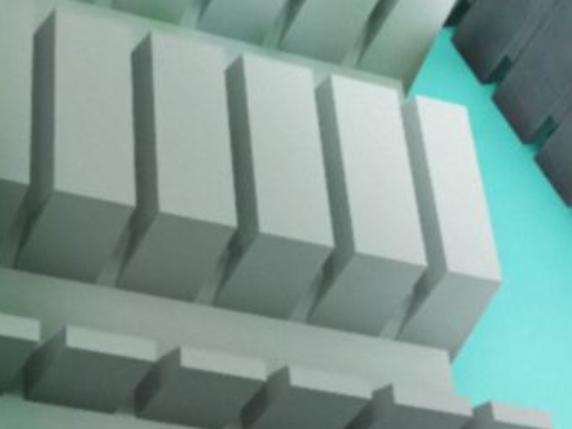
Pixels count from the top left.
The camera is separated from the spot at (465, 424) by two hundred four millimetres.
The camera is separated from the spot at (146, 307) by two hundred nine millimetres.
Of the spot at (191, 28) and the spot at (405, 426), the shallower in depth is the spot at (405, 426).
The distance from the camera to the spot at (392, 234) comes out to two hundred seventeen millimetres.
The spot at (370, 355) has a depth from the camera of two hundred twenty-one millimetres.
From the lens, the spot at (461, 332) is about two hundred twenty-six millimetres away.
